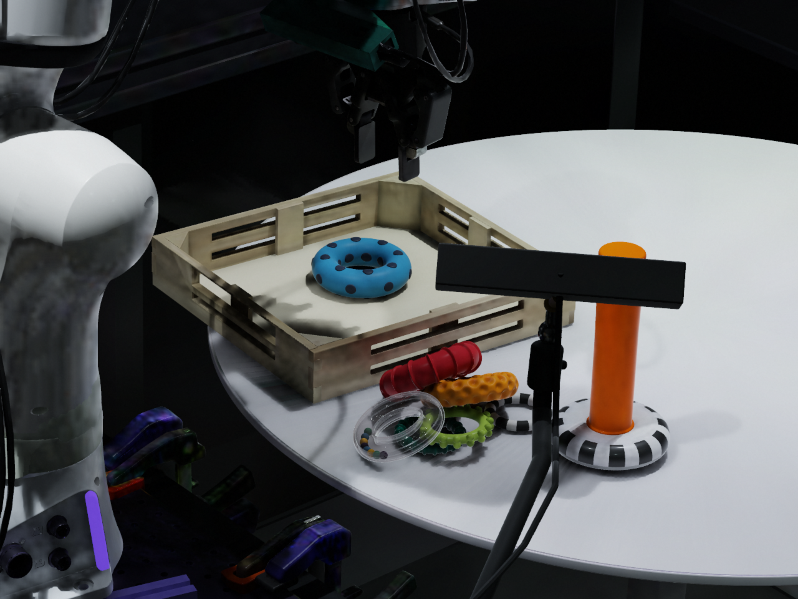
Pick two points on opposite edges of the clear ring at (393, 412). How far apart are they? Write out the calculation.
True span ≈ 8.3 cm
Edges: (356, 448), (441, 405)
Span in the image = √((441 - 356)² + (448 - 405)²) = 95 px
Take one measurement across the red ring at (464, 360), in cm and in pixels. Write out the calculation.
True span ≈ 9.5 cm
Edges: (379, 385), (481, 353)
Span in the image = √((481 - 379)² + (385 - 353)²) = 107 px
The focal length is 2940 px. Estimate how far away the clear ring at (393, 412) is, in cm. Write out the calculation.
Distance = focal length × true span / span in the image = 2940 × 8.3 / 95 = 256.9 cm
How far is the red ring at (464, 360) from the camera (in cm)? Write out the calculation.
Distance = focal length × true span / span in the image = 2940 × 9.5 / 107 = 261.0 cm
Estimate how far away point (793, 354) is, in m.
2.757
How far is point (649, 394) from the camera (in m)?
2.679
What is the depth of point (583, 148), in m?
3.167
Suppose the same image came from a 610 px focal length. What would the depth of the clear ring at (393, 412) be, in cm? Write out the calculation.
Distance = focal length × true span / span in the image = 610 × 8.3 / 95 = 53.3 cm
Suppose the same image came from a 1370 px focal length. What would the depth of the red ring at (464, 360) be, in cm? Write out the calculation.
Distance = focal length × true span / span in the image = 1370 × 9.5 / 107 = 121.6 cm
